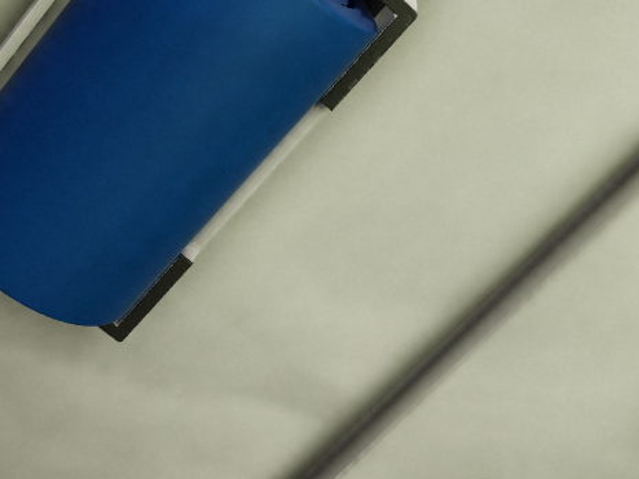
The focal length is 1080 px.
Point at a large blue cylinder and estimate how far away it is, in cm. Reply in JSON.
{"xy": [260, 13], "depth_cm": 13.0}
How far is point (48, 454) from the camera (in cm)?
19.4
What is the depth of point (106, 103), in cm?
13.4
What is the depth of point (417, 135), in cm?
17.0
